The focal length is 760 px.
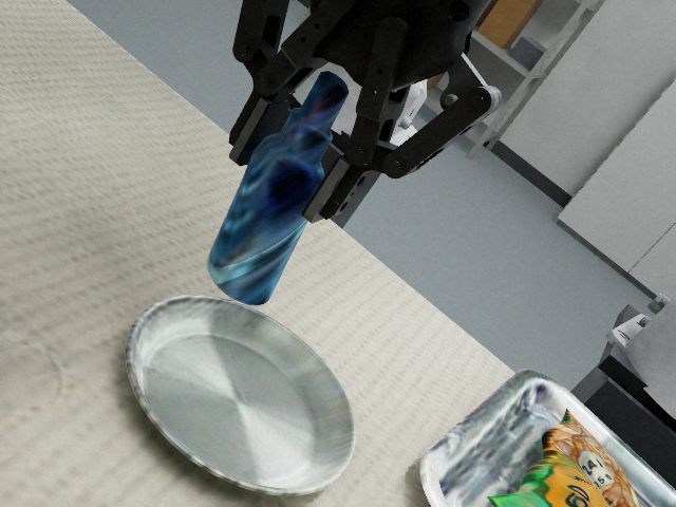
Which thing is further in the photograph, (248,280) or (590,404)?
(590,404)

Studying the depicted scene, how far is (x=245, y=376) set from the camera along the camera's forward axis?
455 millimetres

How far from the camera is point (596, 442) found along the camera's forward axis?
22.51 inches

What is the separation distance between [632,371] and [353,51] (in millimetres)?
568

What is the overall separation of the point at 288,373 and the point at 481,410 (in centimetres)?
15.3

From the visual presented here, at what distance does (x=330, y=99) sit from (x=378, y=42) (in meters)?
0.038

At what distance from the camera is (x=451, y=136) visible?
0.335 metres

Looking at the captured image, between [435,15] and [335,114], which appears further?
[335,114]

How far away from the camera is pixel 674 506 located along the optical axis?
60.8 centimetres

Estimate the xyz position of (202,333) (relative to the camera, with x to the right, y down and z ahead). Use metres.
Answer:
(-0.083, 0.049, 0.464)

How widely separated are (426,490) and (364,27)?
0.262m

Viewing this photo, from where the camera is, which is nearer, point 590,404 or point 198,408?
point 198,408

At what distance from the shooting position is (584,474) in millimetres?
529

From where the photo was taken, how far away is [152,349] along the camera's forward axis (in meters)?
0.428

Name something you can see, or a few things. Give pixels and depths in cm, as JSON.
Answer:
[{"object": "round plate", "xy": [254, 374], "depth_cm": 46.1}, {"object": "blue bottle", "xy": [267, 200], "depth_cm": 37.2}]

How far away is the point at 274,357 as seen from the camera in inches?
19.01

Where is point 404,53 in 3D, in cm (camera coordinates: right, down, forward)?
(2.9, -8.9, 33.6)

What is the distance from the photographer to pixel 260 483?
0.395 metres
